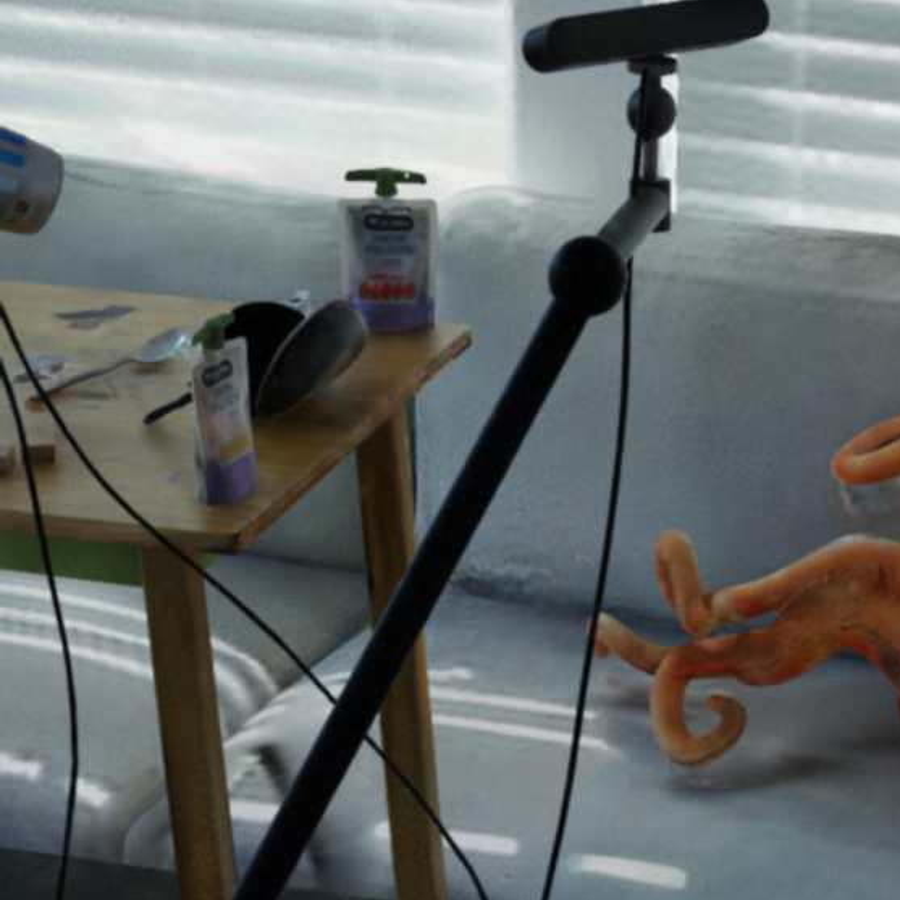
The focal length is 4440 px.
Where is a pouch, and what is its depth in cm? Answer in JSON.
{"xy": [403, 256], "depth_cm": 352.1}
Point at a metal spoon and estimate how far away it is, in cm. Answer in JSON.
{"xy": [164, 341], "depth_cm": 348.1}
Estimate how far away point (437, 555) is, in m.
2.598
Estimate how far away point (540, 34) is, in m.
2.763
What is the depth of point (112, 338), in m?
3.525
